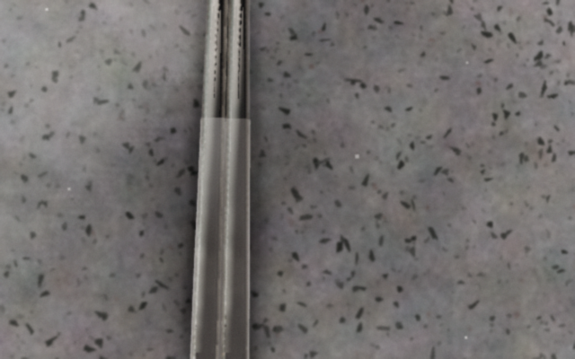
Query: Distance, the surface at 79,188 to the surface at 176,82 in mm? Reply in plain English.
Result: That's roughly 33mm.
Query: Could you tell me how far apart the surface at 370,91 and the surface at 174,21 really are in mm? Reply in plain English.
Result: ~49mm
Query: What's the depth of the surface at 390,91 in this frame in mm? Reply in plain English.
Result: I'd estimate 162mm.
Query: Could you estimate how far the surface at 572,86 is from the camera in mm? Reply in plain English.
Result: That's 166mm.
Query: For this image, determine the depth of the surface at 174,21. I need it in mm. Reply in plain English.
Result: Roughly 159mm from the viewpoint.
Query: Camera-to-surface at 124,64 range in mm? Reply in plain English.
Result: That's 157mm.
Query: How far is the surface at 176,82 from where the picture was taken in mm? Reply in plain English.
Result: About 158mm from the camera.
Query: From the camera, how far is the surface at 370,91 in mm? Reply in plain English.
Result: 161mm from the camera.
